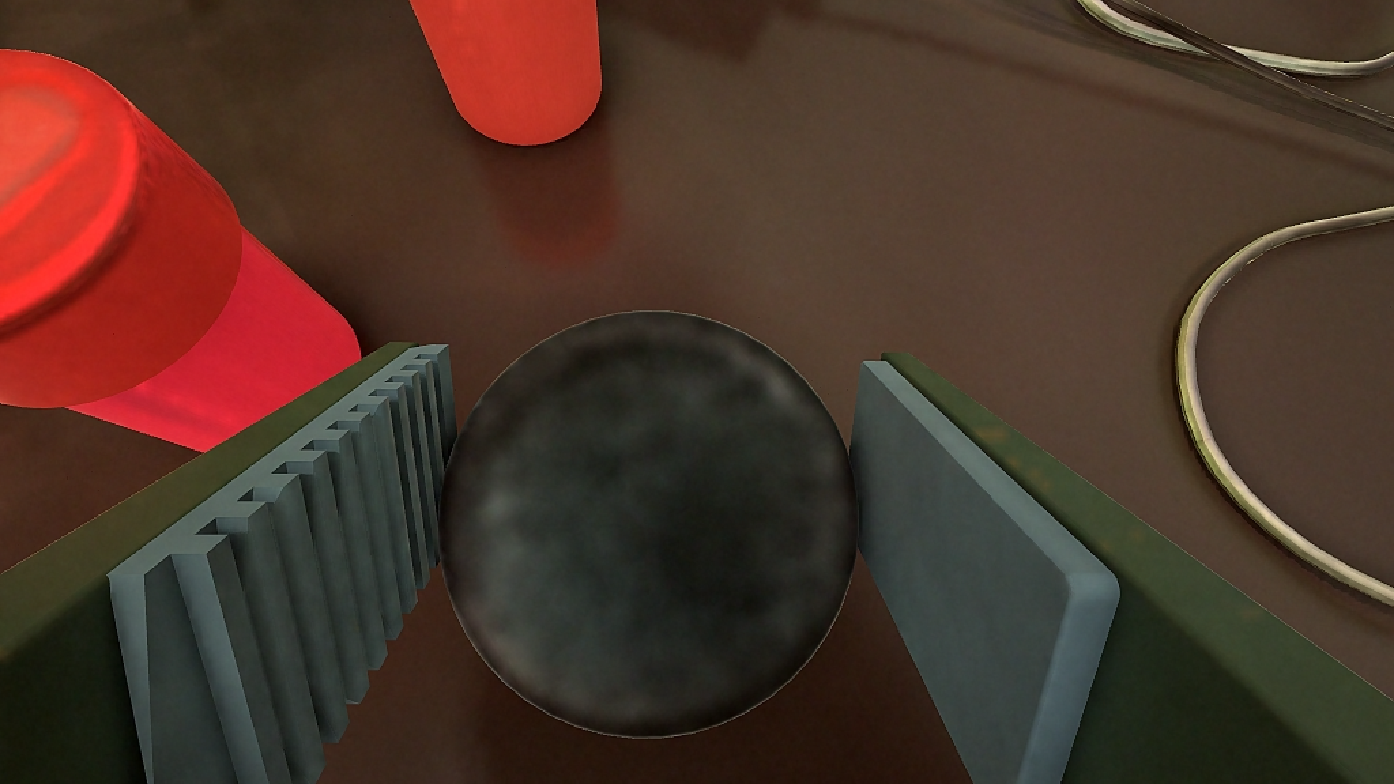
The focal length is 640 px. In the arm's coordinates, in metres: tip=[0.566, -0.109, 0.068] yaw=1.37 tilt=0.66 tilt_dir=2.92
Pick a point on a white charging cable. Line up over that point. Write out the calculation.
White charging cable: at (1263, 516)
Where the gripper would land: (653, 513)
Error right in the picture: about 0.158 m
Error up in the picture: about -0.001 m
Picture right, in the arm's axes = (cos(yaw), sin(yaw)) = (cos(1.37), sin(1.37)) = (0.199, 0.980)
Picture up, in the arm's axes = (-sin(yaw), cos(yaw)) = (-0.980, 0.199)
Move = error right * picture right + error up * picture up = 0.158 * (0.199, 0.980) + (-0.001) * (-0.980, 0.199) = (0.032, 0.155) m
Goal = tip + move = (0.566, -0.109) + (0.032, 0.155) = (0.598, 0.046) m
Distance to move = sqrt(0.032^2 + 0.155^2) = 0.158 m
Lined up to begin with (within 0.02 m)? 0.158 >= 0.02, so no
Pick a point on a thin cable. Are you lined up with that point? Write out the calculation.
Thin cable: at (1357, 109)
Where the gripper would land: (653, 513)
Error right in the picture: about 0.224 m
Error up in the picture: about 0.127 m
Picture right, in the arm's axes = (cos(yaw), sin(yaw)) = (cos(1.37), sin(1.37)) = (0.199, 0.980)
Picture up, in the arm's axes = (-sin(yaw), cos(yaw)) = (-0.980, 0.199)
Move = error right * picture right + error up * picture up = 0.224 * (0.199, 0.980) + 0.127 * (-0.980, 0.199) = (-0.080, 0.245) m
Goal = tip + move = (0.566, -0.109) + (-0.080, 0.245) = (0.486, 0.136) m
Distance to move = sqrt((-0.080)^2 + 0.245^2) = 0.258 m
Lined up (within 0.02 m)? 0.258 >= 0.02, so no
